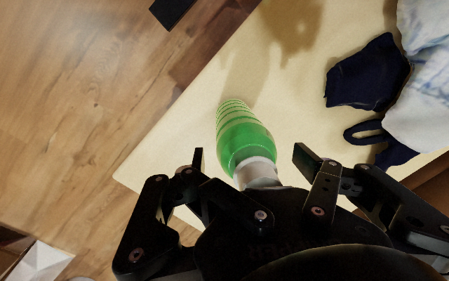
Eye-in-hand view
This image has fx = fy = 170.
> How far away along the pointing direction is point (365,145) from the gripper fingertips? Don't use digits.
Five inches.
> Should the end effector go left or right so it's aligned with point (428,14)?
Right.
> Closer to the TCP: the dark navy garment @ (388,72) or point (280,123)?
Point (280,123).
